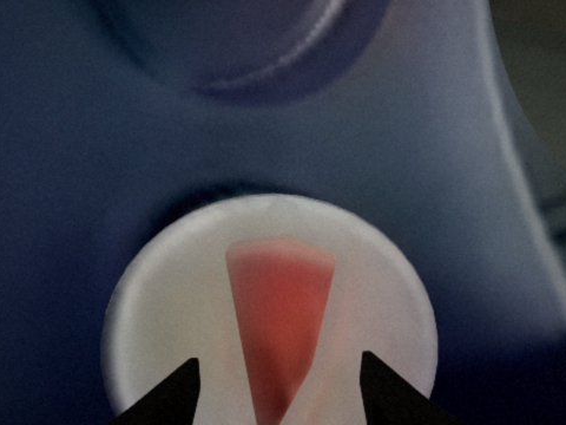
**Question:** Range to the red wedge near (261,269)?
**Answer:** 12.4 centimeters from the camera.

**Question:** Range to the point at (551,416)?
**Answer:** 11.9 centimeters from the camera.

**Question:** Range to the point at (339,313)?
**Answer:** 14.9 centimeters from the camera.

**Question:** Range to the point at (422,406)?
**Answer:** 6.7 centimeters from the camera.

